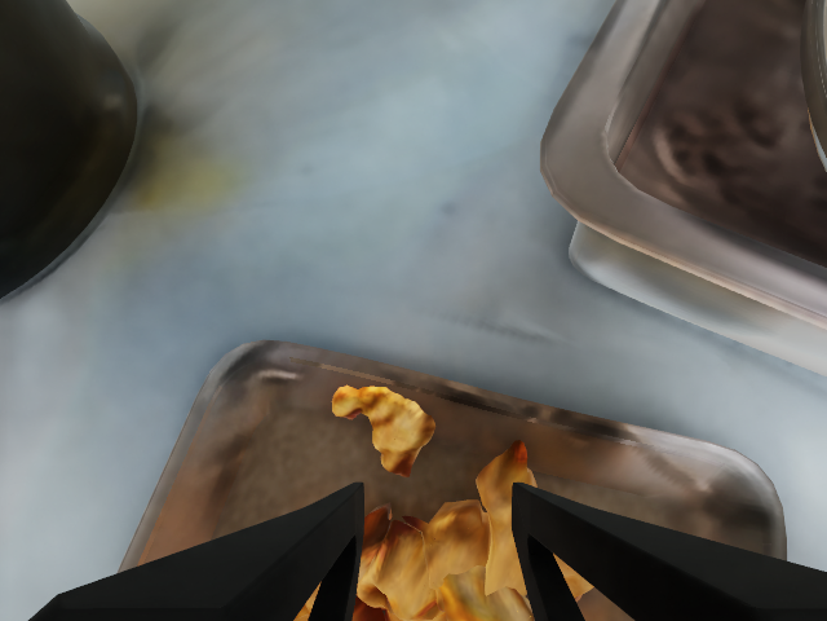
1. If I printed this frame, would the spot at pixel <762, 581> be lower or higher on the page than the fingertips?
lower
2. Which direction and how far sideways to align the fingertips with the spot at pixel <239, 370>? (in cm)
left 8.5 cm
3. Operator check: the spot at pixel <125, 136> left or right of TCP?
left
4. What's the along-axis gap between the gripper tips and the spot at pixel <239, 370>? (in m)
0.064 m
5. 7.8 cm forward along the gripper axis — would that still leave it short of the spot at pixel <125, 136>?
yep
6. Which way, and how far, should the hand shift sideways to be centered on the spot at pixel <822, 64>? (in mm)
right 152 mm
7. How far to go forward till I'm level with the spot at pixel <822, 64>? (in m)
0.051 m
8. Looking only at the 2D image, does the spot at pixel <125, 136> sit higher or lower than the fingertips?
higher
